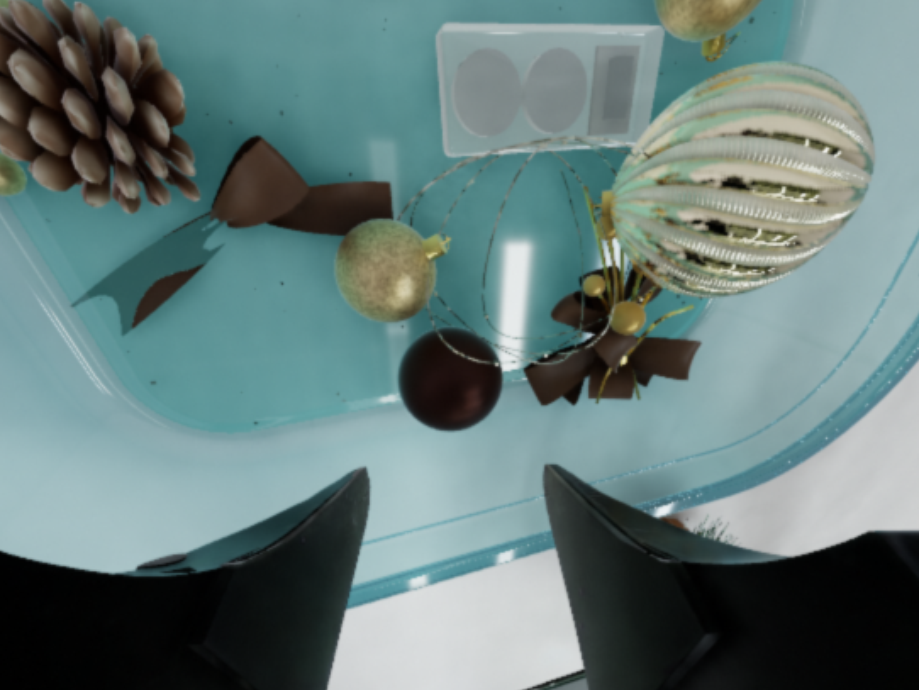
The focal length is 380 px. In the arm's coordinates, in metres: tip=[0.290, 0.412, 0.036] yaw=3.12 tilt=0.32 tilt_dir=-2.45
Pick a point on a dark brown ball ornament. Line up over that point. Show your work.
Dark brown ball ornament: at (436, 404)
Where the gripper would land: (440, 422)
Gap right in the image ~ -0.001 m
Gap up in the image ~ 0.010 m
Image right, in the arm's axes = (cos(yaw), sin(yaw)) = (cos(3.12), sin(3.12)) = (-1.000, 0.022)
Image up, in the arm's axes = (-sin(yaw), cos(yaw)) = (-0.022, -1.000)
Move = gap right * image right + gap up * image up = -0.001 * (-1.000, 0.022) + 0.010 * (-0.022, -1.000) = (0.001, -0.010) m
Goal = tip + move = (0.290, 0.412) + (0.001, -0.010) = (0.291, 0.402) m
Distance to move = sqrt(0.001**2 + (-0.010)**2) = 0.010 m
Already lined up (within 0.02 m)? 0.010 < 0.02, so yes
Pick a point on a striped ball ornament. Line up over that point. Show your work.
Striped ball ornament: at (711, 224)
Where the gripper would land: (440, 422)
Gap right in the image ~ 0.089 m
Gap up in the image ~ 0.078 m
Image right, in the arm's axes = (cos(yaw), sin(yaw)) = (cos(3.12), sin(3.12)) = (-1.000, 0.022)
Image up, in the arm's axes = (-sin(yaw), cos(yaw)) = (-0.022, -1.000)
Move = gap right * image right + gap up * image up = 0.089 * (-1.000, 0.022) + 0.078 * (-0.022, -1.000) = (-0.091, -0.076) m
Goal = tip + move = (0.290, 0.412) + (-0.091, -0.076) = (0.199, 0.336) m
Distance to move = sqrt((-0.091)**2 + (-0.076)**2) = 0.119 m
Already lined up (within 0.02 m)? 0.119 >= 0.02, so no
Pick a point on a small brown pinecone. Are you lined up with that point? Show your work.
Small brown pinecone: at (111, 89)
Where the gripper would land: (440, 422)
Gap right in the image ~ -0.074 m
Gap up in the image ~ 0.111 m
Image right, in the arm's axes = (cos(yaw), sin(yaw)) = (cos(3.12), sin(3.12)) = (-1.000, 0.022)
Image up, in the arm's axes = (-sin(yaw), cos(yaw)) = (-0.022, -1.000)
Move = gap right * image right + gap up * image up = -0.074 * (-1.000, 0.022) + 0.111 * (-0.022, -1.000) = (0.072, -0.113) m
Goal = tip + move = (0.290, 0.412) + (0.072, -0.113) = (0.362, 0.299) m
Distance to move = sqrt(0.072**2 + (-0.113)**2) = 0.134 m
Lined up (within 0.02 m)? 0.134 >= 0.02, so no
